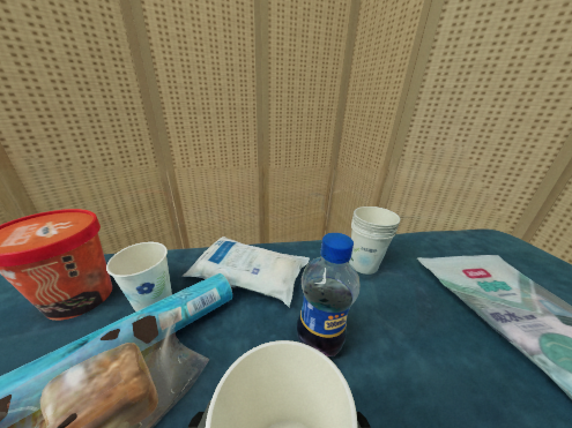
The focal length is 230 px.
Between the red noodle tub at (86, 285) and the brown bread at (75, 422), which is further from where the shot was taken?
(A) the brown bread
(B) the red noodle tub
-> (B) the red noodle tub
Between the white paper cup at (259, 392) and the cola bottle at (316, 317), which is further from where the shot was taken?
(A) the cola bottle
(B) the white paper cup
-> (A) the cola bottle
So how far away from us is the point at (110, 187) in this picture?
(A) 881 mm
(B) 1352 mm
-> (A) 881 mm
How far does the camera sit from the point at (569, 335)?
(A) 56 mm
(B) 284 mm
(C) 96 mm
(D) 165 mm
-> (B) 284 mm
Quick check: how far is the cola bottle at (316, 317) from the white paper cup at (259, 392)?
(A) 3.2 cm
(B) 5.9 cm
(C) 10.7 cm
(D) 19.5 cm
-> (C) 10.7 cm
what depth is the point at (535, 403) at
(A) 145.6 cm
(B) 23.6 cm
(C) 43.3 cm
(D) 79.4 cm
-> (B) 23.6 cm
